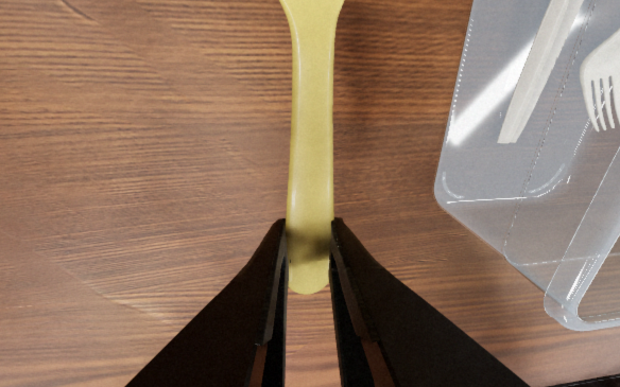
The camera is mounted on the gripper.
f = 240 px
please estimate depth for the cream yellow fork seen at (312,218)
roughly 9.1 centimetres
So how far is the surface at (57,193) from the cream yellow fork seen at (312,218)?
roughly 15.9 centimetres
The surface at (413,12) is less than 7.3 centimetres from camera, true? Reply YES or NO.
NO
